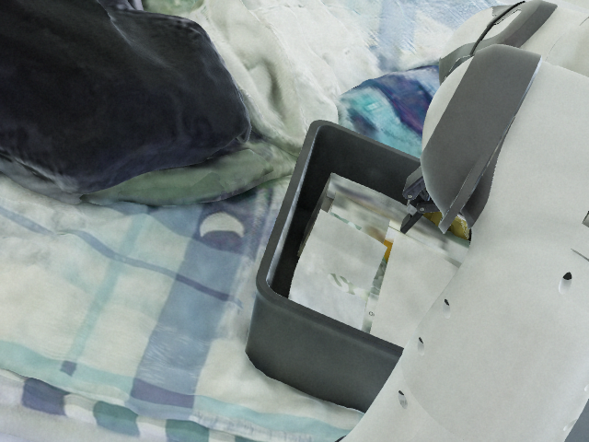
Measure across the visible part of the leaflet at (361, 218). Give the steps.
True span ≈ 6.7 cm
Edge pixels: (332, 202), (386, 232)
Apparent span = √((386 - 332)² + (232 - 202)²) = 62 px
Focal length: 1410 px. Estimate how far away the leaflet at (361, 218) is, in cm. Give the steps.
Depth = focal length · true span / apparent span = 1410 · 6.7 / 62 = 152.4 cm
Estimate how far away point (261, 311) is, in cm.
135.9
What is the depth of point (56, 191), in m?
1.489
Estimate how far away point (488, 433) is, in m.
0.806
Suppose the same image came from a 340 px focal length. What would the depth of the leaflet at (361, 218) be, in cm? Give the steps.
Depth = focal length · true span / apparent span = 340 · 6.7 / 62 = 36.7 cm
